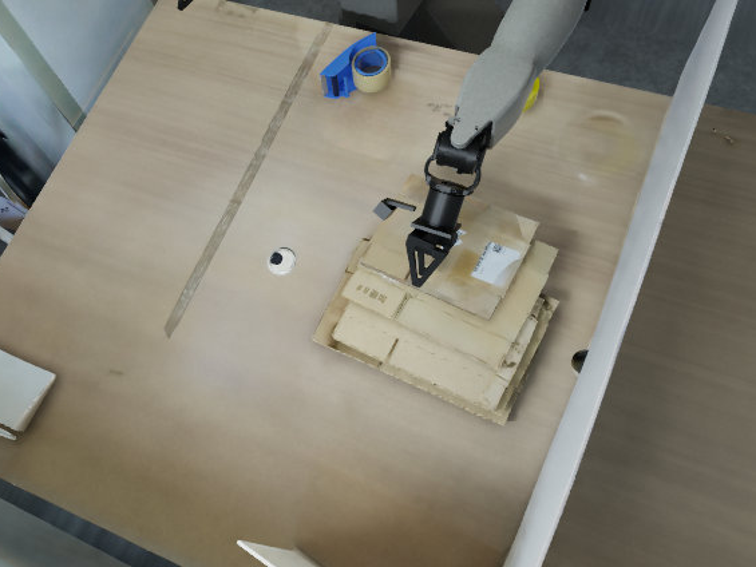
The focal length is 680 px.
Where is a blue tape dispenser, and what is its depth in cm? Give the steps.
Location: (347, 79)
Opposite edges: (322, 93), (388, 53)
Apparent size = sqrt((388 - 322)**2 + (93 - 53)**2) = 77 px
Physical size ~ 16.3 cm
Depth = focal length * physical size / apparent size = 680 * 16.3 / 77 = 143.9 cm
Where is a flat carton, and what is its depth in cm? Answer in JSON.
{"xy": [466, 336], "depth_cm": 116.4}
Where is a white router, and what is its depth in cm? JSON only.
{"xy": [12, 385], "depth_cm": 133.4}
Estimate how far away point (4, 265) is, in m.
1.476
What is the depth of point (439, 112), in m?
1.441
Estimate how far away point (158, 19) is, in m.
1.666
